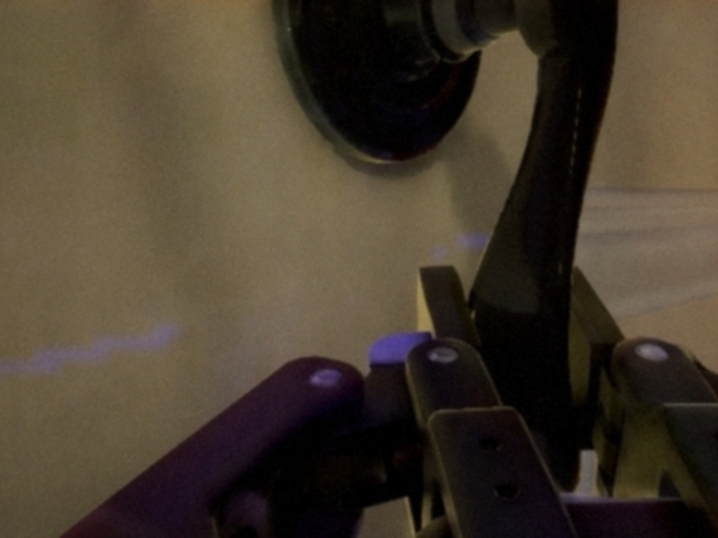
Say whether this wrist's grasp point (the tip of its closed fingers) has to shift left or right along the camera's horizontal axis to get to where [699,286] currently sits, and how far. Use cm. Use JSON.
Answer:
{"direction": "right", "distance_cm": 12.5}

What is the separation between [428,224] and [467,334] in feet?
0.234

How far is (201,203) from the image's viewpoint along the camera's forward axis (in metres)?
0.153

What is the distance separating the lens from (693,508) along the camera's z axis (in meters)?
0.089

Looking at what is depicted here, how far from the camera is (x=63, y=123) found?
13.2 centimetres

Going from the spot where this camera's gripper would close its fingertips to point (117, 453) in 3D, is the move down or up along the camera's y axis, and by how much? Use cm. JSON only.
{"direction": "down", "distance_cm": 2.4}

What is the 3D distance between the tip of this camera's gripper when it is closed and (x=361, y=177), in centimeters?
4.5

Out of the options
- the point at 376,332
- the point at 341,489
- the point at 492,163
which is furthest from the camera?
the point at 492,163

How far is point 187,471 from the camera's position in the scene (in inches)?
3.80

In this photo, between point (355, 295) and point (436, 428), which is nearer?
point (436, 428)

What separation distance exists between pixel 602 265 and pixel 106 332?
20.4 centimetres

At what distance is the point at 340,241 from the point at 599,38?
7.0cm

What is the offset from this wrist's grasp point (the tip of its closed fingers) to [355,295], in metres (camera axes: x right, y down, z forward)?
(-0.031, -0.003, 0.017)

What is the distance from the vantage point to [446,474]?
3.54 inches

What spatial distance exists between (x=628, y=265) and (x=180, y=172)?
21.3 cm

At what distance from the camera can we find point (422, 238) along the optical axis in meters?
0.202

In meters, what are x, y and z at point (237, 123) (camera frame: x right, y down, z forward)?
(-0.024, -0.029, 0.157)

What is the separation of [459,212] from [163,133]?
92 mm

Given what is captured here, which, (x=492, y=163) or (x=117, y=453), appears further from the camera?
(x=492, y=163)

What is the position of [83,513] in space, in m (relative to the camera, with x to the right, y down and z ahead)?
(-0.049, 0.043, 0.142)

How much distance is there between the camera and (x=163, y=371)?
151 millimetres

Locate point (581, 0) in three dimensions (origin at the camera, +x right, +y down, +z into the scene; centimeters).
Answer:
(4.1, -4.9, 14.4)

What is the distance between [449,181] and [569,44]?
0.220 feet

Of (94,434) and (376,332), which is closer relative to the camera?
(94,434)

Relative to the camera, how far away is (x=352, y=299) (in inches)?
7.31

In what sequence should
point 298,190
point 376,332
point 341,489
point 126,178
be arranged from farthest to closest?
point 376,332 → point 298,190 → point 126,178 → point 341,489

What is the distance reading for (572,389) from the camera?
0.145 metres
